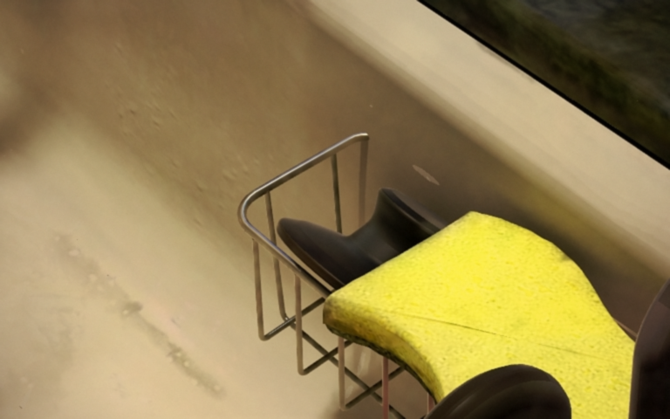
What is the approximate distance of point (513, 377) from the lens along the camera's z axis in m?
0.295

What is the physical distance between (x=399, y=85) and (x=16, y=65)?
28.6cm

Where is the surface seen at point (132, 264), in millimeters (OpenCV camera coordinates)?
(-94, 26, 818)

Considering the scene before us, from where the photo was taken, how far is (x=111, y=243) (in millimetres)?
826

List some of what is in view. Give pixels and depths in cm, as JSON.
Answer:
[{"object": "wire sponge caddy", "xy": [286, 260], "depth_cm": 62.0}]

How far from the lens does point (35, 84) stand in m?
0.852

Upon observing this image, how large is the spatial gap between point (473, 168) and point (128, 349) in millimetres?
234

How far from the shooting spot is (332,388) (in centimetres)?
74.5

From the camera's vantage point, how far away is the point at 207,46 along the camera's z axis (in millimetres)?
723

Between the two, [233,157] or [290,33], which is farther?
[233,157]

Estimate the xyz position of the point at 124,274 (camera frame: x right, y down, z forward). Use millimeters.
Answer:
(-98, 30, 818)

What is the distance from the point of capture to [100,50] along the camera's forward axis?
788mm

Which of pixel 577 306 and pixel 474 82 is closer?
pixel 577 306

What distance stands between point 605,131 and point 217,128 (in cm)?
20.8

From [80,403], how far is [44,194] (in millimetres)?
124

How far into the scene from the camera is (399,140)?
2.137 feet

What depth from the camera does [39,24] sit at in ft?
2.688
